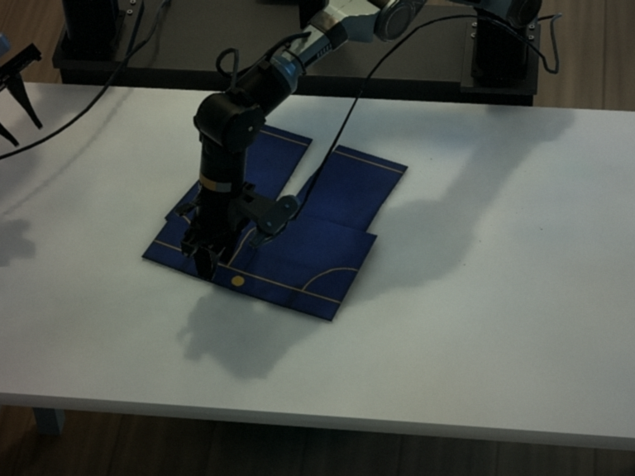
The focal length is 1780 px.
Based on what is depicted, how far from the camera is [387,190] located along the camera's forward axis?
243.3 centimetres

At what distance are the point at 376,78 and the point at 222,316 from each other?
494mm

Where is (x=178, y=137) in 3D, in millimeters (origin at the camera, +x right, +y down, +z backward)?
(-199, -144, -2536)

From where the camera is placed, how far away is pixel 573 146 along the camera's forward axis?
2485mm

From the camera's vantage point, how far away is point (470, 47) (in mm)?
2609

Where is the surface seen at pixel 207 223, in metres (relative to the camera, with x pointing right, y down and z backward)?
(-0.139, -0.018, -2.243)

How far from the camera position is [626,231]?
2.36m

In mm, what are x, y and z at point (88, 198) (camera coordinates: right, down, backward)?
(-317, -54, -2456)

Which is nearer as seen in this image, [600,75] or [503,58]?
[503,58]

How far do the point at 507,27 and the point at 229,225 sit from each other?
492mm

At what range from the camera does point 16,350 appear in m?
2.26

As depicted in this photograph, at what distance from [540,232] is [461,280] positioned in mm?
137

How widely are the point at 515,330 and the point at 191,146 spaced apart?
566mm

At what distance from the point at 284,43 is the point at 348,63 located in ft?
1.46

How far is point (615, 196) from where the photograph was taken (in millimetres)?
2412

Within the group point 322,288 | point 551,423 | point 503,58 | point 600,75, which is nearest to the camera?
point 551,423

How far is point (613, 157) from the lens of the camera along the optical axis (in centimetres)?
246.6

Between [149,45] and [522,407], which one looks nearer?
[522,407]

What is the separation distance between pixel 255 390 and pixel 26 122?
2.038 ft

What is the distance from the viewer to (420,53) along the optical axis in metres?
2.62

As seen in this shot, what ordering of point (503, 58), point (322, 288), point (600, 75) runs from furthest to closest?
point (600, 75) > point (503, 58) > point (322, 288)

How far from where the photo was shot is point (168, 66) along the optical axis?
262.8 centimetres

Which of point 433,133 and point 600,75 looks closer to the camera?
point 433,133
